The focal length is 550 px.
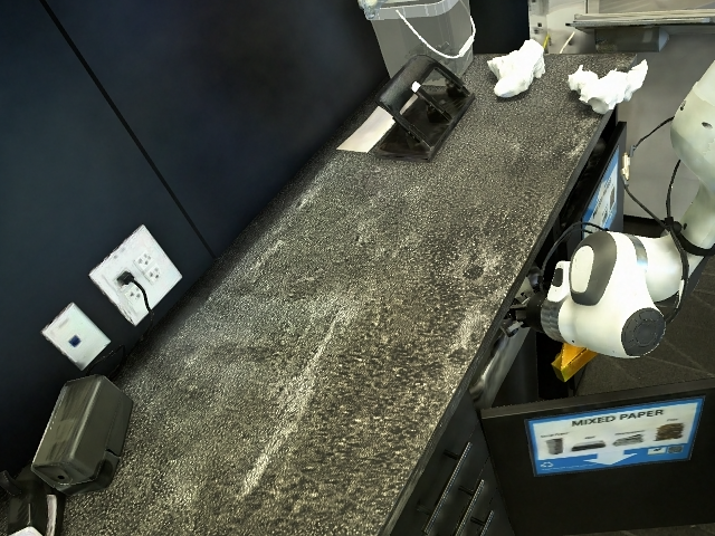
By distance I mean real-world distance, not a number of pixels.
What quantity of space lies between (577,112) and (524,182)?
0.823 feet

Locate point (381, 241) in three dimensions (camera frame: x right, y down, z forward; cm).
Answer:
(4.8, -5.2, 109.6)

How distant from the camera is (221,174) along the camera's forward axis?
1.18 metres

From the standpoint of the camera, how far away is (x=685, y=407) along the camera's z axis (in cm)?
92.2

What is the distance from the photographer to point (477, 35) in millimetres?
1980

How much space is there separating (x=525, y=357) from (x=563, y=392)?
1.227 ft

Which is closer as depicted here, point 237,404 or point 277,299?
point 237,404

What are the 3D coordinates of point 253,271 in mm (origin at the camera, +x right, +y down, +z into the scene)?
(-218, 8, 1149)

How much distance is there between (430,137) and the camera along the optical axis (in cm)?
126.8

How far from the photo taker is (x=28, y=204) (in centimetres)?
88.0

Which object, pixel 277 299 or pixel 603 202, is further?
pixel 603 202

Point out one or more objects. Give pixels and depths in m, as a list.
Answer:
- white crumpled paper (514, 67): 1.290 m
- dark grey box (86, 453): 0.853 m

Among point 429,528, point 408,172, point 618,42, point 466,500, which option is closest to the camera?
point 429,528

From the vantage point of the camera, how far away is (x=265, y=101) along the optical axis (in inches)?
48.66

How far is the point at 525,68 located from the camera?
1284 millimetres

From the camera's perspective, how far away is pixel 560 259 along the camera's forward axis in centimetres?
123.9

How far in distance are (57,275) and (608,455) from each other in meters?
1.05

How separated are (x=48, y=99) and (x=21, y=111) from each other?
45 millimetres
